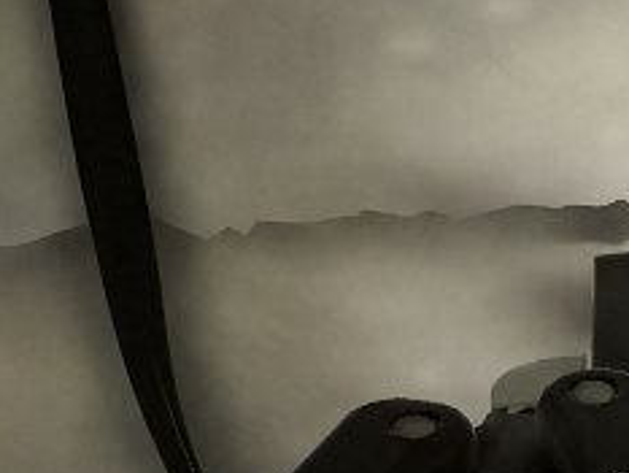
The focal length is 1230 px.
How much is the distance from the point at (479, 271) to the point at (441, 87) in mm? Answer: 33 millimetres
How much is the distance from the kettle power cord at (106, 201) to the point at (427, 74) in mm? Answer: 49 millimetres
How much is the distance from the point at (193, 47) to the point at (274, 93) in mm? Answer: 11 millimetres
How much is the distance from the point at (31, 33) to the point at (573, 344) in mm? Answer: 82 millimetres
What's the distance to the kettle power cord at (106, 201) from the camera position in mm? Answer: 174 millimetres
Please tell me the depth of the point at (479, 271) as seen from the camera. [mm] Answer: 175 millimetres
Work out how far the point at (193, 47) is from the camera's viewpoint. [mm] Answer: 158 millimetres
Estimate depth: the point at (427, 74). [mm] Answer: 153 millimetres
